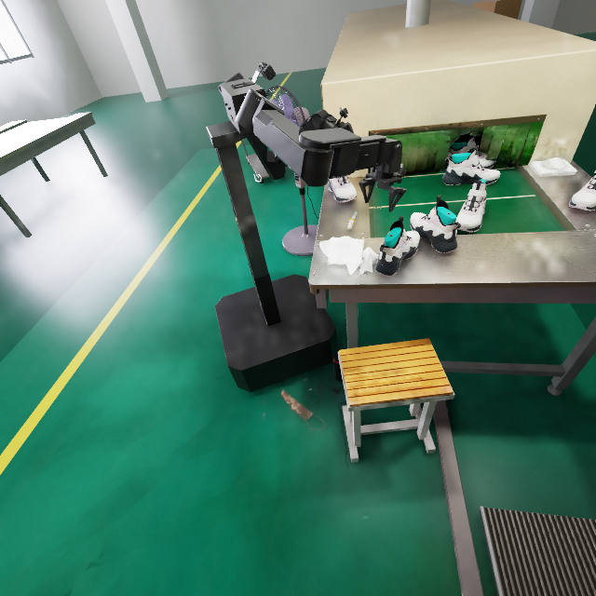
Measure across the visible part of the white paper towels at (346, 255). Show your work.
Real size ~ 13.9 cm
Edges: (325, 255), (361, 255)
Size in the image = 361 - 325 = 36 px
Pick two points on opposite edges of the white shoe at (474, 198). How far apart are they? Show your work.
Real size ~ 21.1 cm
Edges: (466, 231), (479, 179)
Size in the image = sqrt((479 - 466)**2 + (231 - 179)**2) = 54 px
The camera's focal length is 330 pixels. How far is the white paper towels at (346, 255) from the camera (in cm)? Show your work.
Depth = focal length * real size / size in the image = 330 * 13.9 / 36 = 127.4 cm
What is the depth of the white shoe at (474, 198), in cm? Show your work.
Depth = focal length * real size / size in the image = 330 * 21.1 / 54 = 128.9 cm
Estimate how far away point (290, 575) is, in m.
1.25
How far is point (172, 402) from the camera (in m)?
1.87
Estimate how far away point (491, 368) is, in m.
1.56
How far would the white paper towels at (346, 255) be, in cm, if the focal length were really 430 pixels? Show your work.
Depth = focal length * real size / size in the image = 430 * 13.9 / 36 = 166.0 cm
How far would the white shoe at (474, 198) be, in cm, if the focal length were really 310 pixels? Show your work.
Depth = focal length * real size / size in the image = 310 * 21.1 / 54 = 121.1 cm
